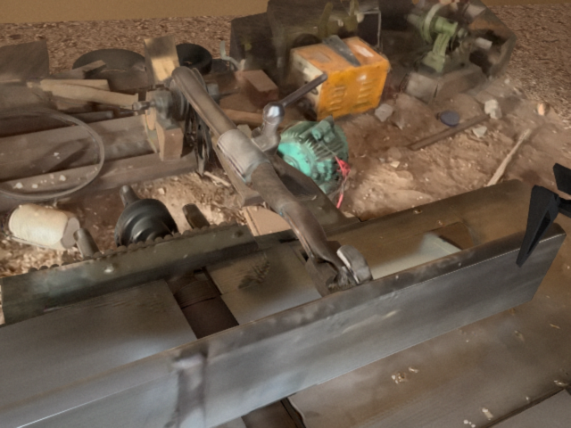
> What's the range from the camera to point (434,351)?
Somewhere near 77.7 centimeters.
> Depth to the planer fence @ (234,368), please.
The camera is 60.4 centimeters from the planer fence @ (234,368).
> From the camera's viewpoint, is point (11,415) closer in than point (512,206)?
Yes
